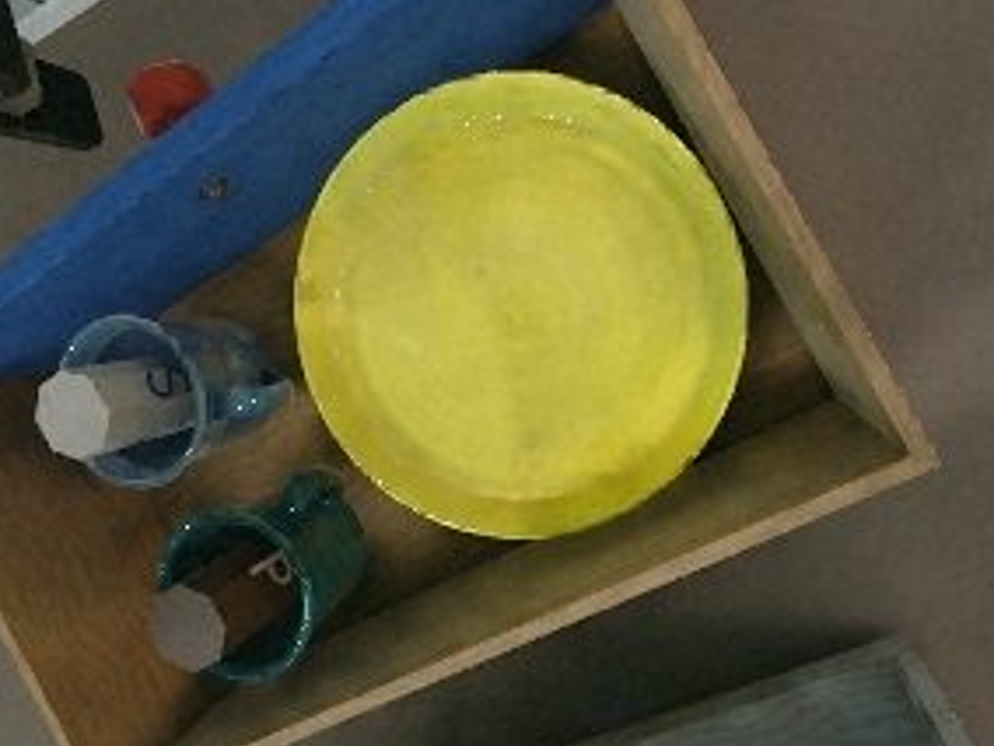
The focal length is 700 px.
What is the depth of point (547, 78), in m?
0.26
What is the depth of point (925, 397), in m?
0.30
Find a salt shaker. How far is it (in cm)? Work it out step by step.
Position in the image: (89, 422)
Endpoints: (104, 364), (125, 448)
Span in the image = √((125 - 104)² + (448 - 364)²) = 87 px
Actual span ≈ 3.6 cm
Distance from the camera = focal length × actual span / span in the image = 700 × 3.6 / 87 = 29.0 cm
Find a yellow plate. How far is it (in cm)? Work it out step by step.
Position in the image: (484, 246)
Endpoints: (357, 140), (685, 468)
Span in the image = √((685 - 357)² + (468 - 140)²) = 464 px
Actual span ≈ 18.6 cm
Distance from the camera = focal length × actual span / span in the image = 700 × 18.6 / 464 = 28.1 cm
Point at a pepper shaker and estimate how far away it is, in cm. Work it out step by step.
Position in the image: (187, 628)
Endpoints: (202, 567), (244, 638)
Span in the image = √((244 - 202)² + (638 - 567)²) = 82 px
Actual span ≈ 3.4 cm
Distance from the camera = focal length × actual span / span in the image = 700 × 3.4 / 82 = 29.0 cm
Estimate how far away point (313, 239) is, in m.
0.30
